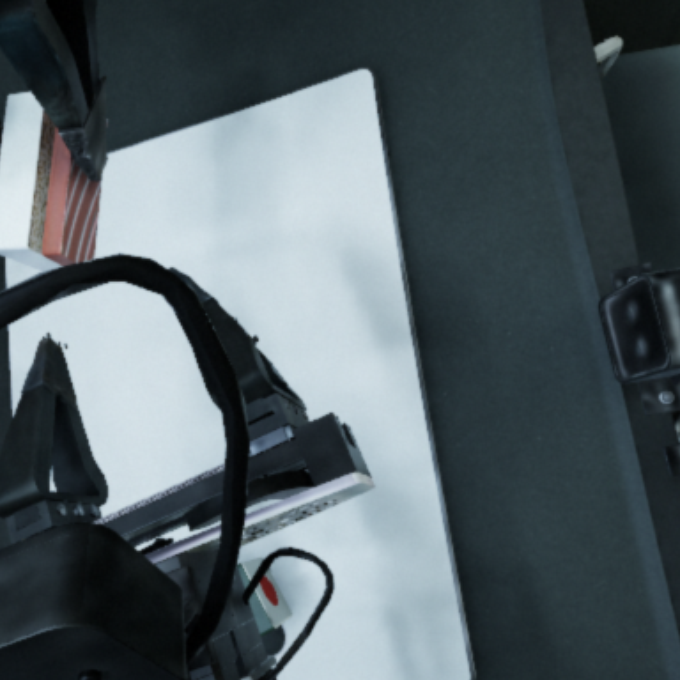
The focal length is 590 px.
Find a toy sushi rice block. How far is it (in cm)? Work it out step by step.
Position in the image: (30, 167)
Endpoints: (16, 94), (25, 265)
Size in the image = sqrt((25 - 16)^2 + (265 - 94)^2) = 171 px
Actual size ≈ 7.4 cm
Distance from the camera = focal length * actual size / size in the image = 590 * 7.4 / 171 = 25.5 cm
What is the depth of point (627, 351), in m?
0.293
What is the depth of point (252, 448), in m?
0.208
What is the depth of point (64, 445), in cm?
26.4
